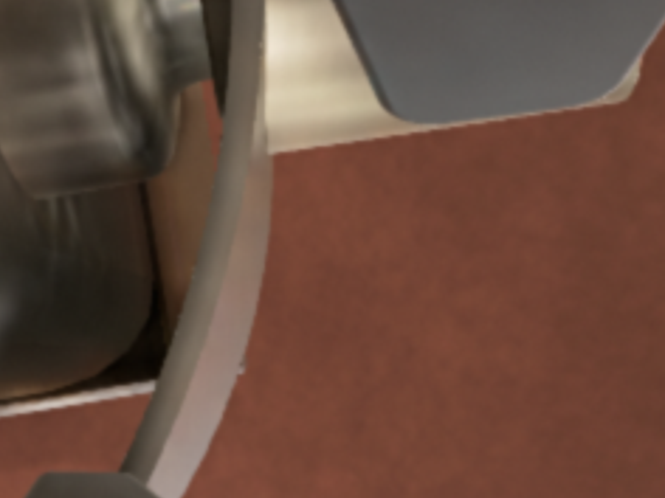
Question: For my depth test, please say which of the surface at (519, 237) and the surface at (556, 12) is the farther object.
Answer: The surface at (519, 237) lies farther out.

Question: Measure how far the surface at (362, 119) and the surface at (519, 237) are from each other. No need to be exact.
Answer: My estimate is 62 centimetres.

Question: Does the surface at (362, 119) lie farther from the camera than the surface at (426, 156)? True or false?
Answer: False

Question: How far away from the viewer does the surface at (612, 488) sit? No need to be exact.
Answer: 72 centimetres or so.

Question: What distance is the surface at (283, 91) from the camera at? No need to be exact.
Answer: It's about 11 centimetres away.

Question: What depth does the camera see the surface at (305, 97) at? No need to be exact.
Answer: It's roughly 11 centimetres from the lens.

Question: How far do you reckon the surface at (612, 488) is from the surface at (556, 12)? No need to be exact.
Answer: Around 64 centimetres.

